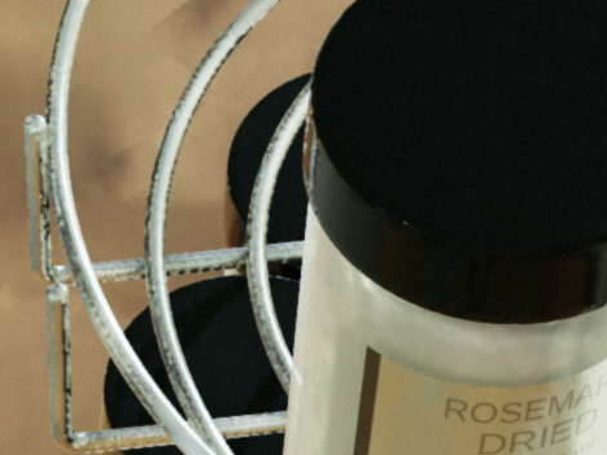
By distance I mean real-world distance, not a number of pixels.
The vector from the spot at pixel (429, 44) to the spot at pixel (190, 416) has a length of 96 millimeters.
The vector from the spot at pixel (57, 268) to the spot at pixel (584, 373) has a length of 114 millimeters.
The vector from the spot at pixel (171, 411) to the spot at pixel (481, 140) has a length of 72 millimeters.
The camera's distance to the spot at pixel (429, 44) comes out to 455 millimeters.
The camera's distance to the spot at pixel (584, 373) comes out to 461 millimeters.
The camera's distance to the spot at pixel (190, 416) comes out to 535 millimeters.
